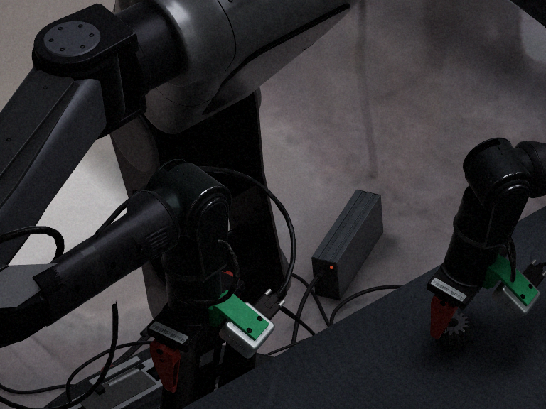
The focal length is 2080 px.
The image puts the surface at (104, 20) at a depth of 2.18 metres.
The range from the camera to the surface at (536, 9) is 2.39 metres.
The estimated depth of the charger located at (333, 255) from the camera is 3.88 metres.
